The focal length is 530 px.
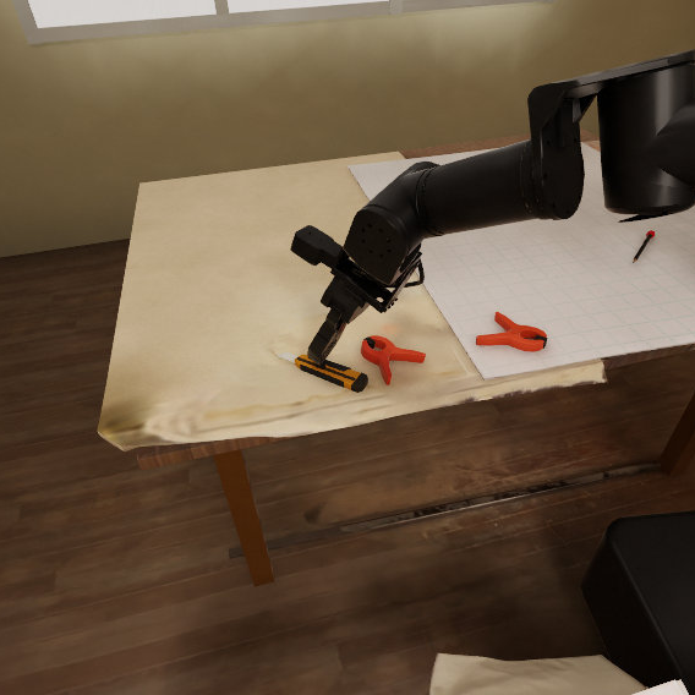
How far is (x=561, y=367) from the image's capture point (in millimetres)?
908

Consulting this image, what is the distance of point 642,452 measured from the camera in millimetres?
1671

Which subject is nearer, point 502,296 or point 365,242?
point 365,242

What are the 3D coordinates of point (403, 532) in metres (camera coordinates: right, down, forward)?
(0.160, 0.534, 1.472)

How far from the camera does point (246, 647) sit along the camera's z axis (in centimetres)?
123.2

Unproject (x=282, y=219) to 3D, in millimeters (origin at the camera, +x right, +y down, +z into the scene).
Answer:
(-175, -338, 1444)

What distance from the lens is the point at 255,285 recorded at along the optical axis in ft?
3.84

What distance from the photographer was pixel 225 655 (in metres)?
1.22

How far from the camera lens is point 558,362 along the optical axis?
2.978 feet

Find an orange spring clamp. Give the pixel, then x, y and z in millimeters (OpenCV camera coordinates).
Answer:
[376,359], at (51, 22, 927)

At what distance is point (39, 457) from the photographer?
5.845 feet

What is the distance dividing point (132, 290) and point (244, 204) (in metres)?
0.49

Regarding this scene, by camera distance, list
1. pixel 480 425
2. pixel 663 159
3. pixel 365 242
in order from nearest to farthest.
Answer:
pixel 663 159 < pixel 365 242 < pixel 480 425

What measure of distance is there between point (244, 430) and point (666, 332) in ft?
2.54

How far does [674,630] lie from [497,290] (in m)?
0.72

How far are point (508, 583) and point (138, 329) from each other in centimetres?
109.9

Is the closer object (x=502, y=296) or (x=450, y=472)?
(x=502, y=296)

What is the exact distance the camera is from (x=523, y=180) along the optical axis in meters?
0.50
